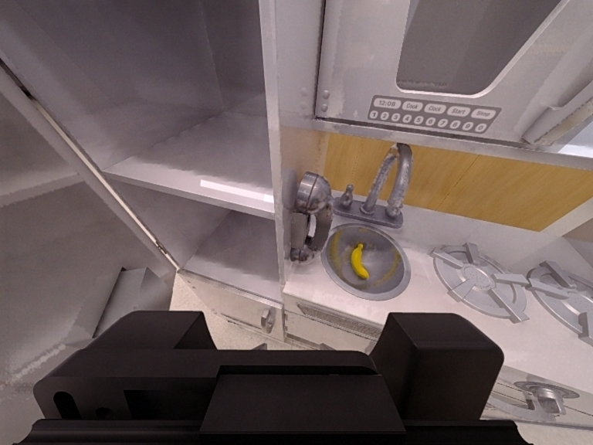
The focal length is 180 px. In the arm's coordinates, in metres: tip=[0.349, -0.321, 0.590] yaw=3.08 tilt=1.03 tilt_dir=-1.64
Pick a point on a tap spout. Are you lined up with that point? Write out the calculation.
Tap spout: pixel (406, 168)
Where the gripper would land if it went straight down: (289, 384)
Gap right in the image: about 0.144 m
Gap up in the image: about 0.188 m
Image right, in the arm's axes = (cos(yaw), sin(yaw)) = (cos(3.08), sin(3.08)) = (-0.998, 0.062)
Image up, in the arm's axes = (-sin(yaw), cos(yaw)) = (-0.062, -0.998)
Move = gap right * image right + gap up * image up = 0.144 * (-0.998, 0.062) + 0.188 * (-0.062, -0.998) = (-0.155, -0.179) m
Goal = tip + move = (0.349, -0.321) + (-0.155, -0.179) = (0.194, -0.500) m
Distance to move = sqrt((-0.155)^2 + (-0.179)^2) = 0.237 m
Lined up (within 0.02 m)? 0.237 >= 0.02, so no
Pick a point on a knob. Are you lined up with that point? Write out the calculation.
Knob: pixel (549, 400)
Where the gripper would land if it went straight down: (289, 384)
Gap right in the image: about 0.334 m
Gap up in the image: about -0.028 m
Image right, in the arm's axes = (cos(yaw), sin(yaw)) = (cos(3.08), sin(3.08)) = (-0.998, 0.062)
Image up, in the arm's axes = (-sin(yaw), cos(yaw)) = (-0.062, -0.998)
Move = gap right * image right + gap up * image up = 0.334 * (-0.998, 0.062) + (-0.028) * (-0.062, -0.998) = (-0.332, 0.049) m
Goal = tip + move = (0.349, -0.321) + (-0.332, 0.049) = (0.017, -0.272) m
Distance to move = sqrt((-0.332)^2 + 0.049^2) = 0.336 m
Lined up (within 0.02 m)? 0.336 >= 0.02, so no
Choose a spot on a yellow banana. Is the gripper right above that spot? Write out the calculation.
Yellow banana: pixel (357, 257)
Where the gripper would land if it went straight down: (289, 384)
Gap right in the image: about 0.131 m
Gap up in the image: about 0.180 m
Image right, in the arm's axes = (cos(yaw), sin(yaw)) = (cos(3.08), sin(3.08)) = (-0.998, 0.062)
Image up, in the arm's axes = (-sin(yaw), cos(yaw)) = (-0.062, -0.998)
Move = gap right * image right + gap up * image up = 0.131 * (-0.998, 0.062) + 0.180 * (-0.062, -0.998) = (-0.142, -0.172) m
Goal = tip + move = (0.349, -0.321) + (-0.142, -0.172) = (0.207, -0.493) m
Distance to move = sqrt((-0.142)^2 + (-0.172)^2) = 0.223 m
Lined up (within 0.02 m)? 0.223 >= 0.02, so no
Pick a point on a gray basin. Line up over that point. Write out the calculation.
Gray basin: pixel (377, 287)
Where the gripper would land if it went straight down: (289, 384)
Gap right in the image: about 0.157 m
Gap up in the image: about 0.120 m
Image right, in the arm's axes = (cos(yaw), sin(yaw)) = (cos(3.08), sin(3.08)) = (-0.998, 0.062)
Image up, in the arm's axes = (-sin(yaw), cos(yaw)) = (-0.062, -0.998)
Move = gap right * image right + gap up * image up = 0.157 * (-0.998, 0.062) + 0.120 * (-0.062, -0.998) = (-0.164, -0.110) m
Goal = tip + move = (0.349, -0.321) + (-0.164, -0.110) = (0.185, -0.431) m
Distance to move = sqrt((-0.164)^2 + (-0.110)^2) = 0.197 m
Already lined up (within 0.02 m)? 0.197 >= 0.02, so no
